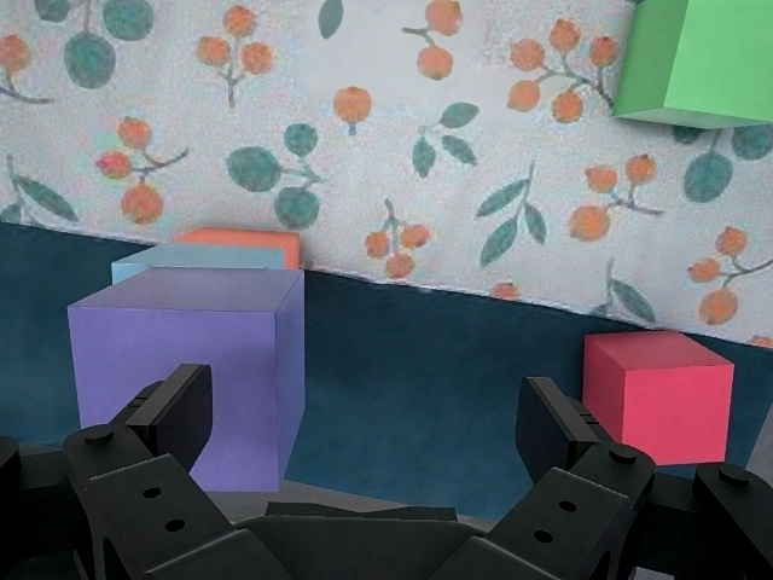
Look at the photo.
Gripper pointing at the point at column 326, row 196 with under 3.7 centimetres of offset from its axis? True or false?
False.
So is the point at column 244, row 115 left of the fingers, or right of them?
Left.
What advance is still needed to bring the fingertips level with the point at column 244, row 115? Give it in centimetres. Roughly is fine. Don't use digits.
Twenty-four centimetres.
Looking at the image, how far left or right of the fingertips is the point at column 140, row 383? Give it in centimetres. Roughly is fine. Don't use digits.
Left: eight centimetres.
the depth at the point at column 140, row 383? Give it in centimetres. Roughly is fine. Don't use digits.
Nineteen centimetres.
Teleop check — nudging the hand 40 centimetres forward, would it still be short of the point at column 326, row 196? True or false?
False.
